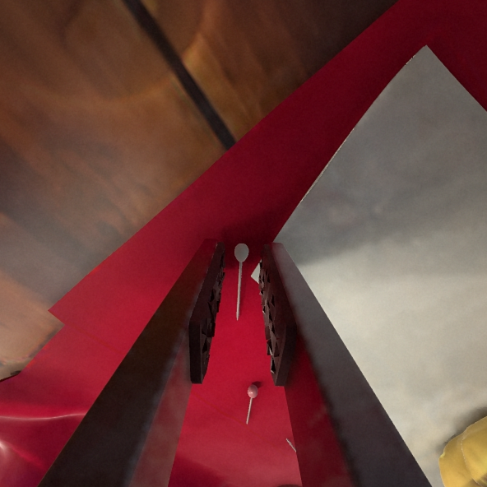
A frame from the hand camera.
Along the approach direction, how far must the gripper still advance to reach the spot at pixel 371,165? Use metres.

0.010 m

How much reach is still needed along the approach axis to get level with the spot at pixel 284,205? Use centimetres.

0.9 cm

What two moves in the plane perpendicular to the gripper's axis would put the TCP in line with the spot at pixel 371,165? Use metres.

right: 0.049 m, then up: 0.035 m

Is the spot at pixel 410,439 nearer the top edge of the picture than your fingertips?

no

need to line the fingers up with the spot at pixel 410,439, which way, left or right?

right

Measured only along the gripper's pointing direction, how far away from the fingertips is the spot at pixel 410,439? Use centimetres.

2.1 cm

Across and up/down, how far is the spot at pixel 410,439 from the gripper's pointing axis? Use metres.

right: 0.146 m, then down: 0.187 m

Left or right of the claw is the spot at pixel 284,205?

right

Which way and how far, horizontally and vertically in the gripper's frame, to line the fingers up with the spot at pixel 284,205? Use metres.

right: 0.017 m, then up: 0.021 m

